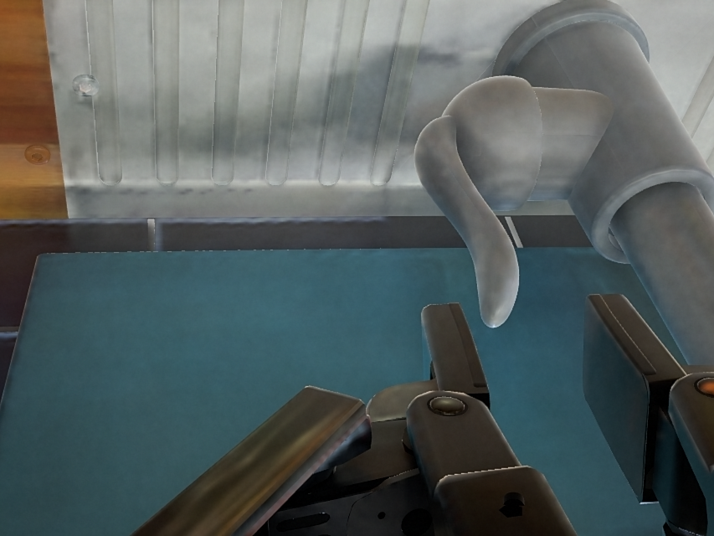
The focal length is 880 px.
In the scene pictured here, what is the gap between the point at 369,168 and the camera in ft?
1.001

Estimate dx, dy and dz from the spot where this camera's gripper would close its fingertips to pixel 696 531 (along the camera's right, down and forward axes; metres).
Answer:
(0.017, 0.022, -0.044)

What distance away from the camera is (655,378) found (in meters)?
0.133

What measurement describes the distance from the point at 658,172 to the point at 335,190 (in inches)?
4.72

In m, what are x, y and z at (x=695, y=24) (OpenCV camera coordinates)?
(0.108, -0.078, 0.285)

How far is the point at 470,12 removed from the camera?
0.267m

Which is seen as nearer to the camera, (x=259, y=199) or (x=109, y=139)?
(x=109, y=139)

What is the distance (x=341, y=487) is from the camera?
0.380ft

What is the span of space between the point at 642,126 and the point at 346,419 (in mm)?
155

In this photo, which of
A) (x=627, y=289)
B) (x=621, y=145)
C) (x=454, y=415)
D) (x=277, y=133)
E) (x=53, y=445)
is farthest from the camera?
(x=277, y=133)

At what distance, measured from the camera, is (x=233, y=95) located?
27.5 cm

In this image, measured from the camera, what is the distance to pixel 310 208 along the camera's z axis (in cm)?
31.4

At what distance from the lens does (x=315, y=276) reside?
246 millimetres

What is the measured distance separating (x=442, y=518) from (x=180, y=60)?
0.645 feet

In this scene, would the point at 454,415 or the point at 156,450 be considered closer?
the point at 454,415

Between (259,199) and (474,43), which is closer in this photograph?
(474,43)

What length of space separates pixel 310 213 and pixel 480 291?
0.123 metres

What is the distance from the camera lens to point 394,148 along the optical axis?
30.2cm

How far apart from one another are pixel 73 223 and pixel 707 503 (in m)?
0.239

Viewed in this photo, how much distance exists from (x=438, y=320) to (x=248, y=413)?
70 mm

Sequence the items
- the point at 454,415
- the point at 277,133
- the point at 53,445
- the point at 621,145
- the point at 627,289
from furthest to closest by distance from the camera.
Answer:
the point at 277,133, the point at 627,289, the point at 621,145, the point at 53,445, the point at 454,415

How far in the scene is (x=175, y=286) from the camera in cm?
23.6

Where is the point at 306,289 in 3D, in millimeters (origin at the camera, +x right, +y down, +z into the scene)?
(-14, 6, 242)

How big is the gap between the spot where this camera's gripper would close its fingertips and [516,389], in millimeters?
58

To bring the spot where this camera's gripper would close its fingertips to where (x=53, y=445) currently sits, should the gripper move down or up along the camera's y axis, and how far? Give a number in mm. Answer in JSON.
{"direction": "down", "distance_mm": 24}

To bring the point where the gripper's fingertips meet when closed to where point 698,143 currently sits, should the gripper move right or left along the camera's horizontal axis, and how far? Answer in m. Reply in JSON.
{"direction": "right", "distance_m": 0.093}

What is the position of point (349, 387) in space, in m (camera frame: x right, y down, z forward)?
(-0.002, 0.029, 0.218)
